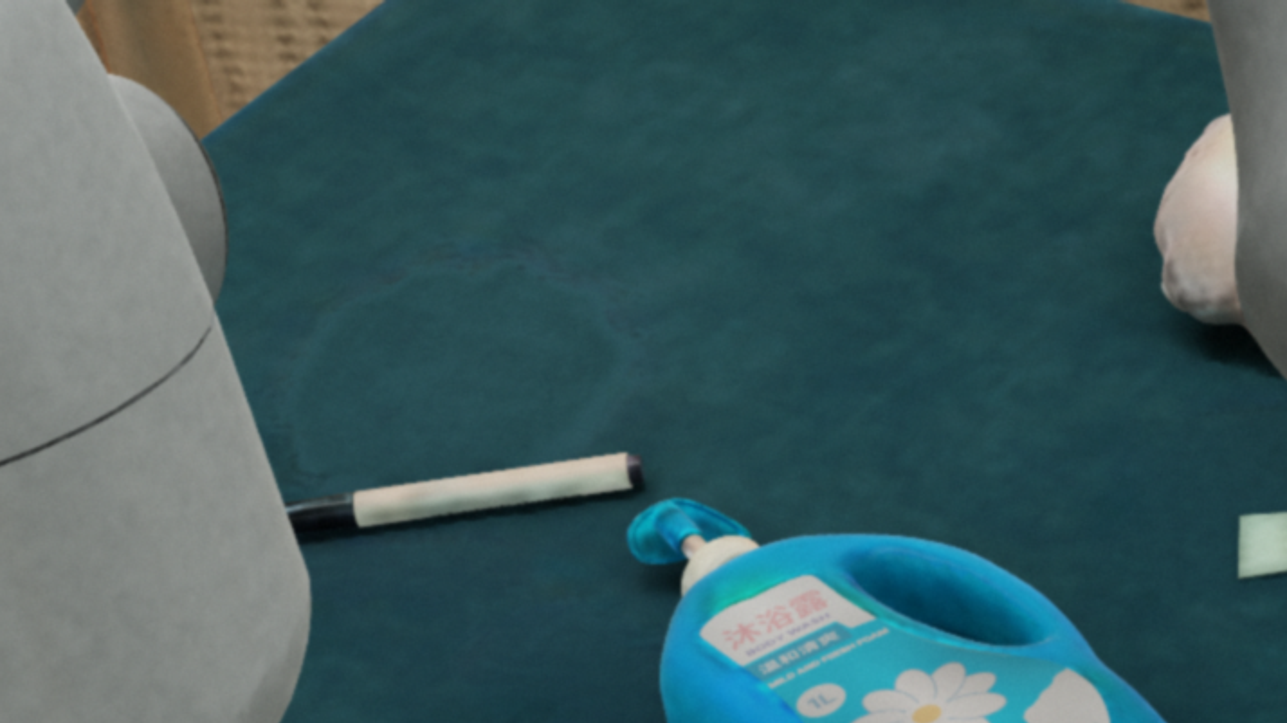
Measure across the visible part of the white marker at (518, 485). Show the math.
True span ≈ 11.5 cm
Edges: (353, 509), (643, 468)
Apparent span = √((643 - 353)² + (509 - 468)²) = 293 px
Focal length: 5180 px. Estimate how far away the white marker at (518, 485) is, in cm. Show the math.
Distance = focal length · true span / apparent span = 5180 · 11.5 / 293 = 203.3 cm
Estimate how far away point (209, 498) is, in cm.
112.9
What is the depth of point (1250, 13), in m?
1.406
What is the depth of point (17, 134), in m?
1.092
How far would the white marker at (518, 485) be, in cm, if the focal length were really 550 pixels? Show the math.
Distance = focal length · true span / apparent span = 550 · 11.5 / 293 = 21.6 cm
